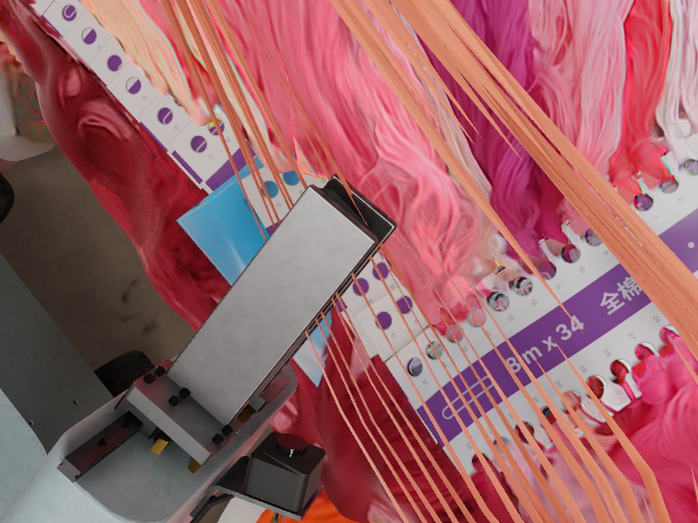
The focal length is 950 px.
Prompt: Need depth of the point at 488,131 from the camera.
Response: 437 millimeters.

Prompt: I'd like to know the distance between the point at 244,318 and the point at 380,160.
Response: 141 millimeters.

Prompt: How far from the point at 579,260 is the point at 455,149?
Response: 78 millimeters.

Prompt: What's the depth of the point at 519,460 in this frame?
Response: 456 millimeters.

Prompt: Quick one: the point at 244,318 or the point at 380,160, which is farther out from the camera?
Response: The point at 380,160.

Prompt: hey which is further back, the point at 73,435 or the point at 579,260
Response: The point at 579,260.

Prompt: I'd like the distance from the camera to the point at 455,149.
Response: 449 millimeters.

